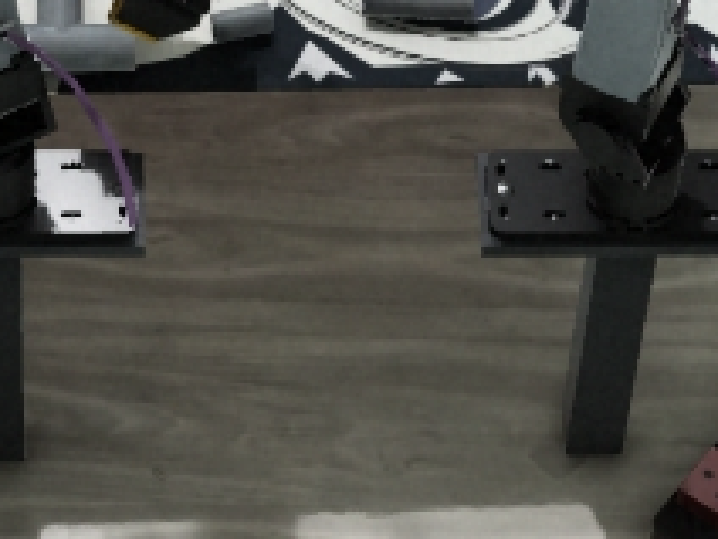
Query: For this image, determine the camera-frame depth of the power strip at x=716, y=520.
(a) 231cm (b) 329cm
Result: b
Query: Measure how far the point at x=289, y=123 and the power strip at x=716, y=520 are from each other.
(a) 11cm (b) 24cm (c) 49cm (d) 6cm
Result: c
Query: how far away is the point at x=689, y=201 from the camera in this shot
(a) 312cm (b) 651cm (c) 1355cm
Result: a
